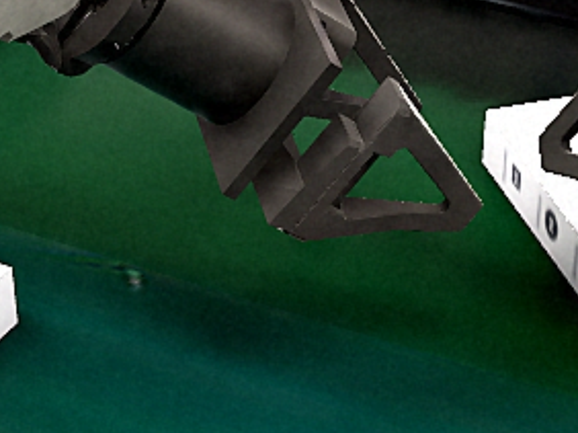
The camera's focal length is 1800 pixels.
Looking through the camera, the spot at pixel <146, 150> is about 863 millimeters away.
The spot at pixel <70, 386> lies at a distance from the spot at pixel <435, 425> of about 146 millimeters.
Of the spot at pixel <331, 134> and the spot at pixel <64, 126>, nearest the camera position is the spot at pixel <331, 134>.
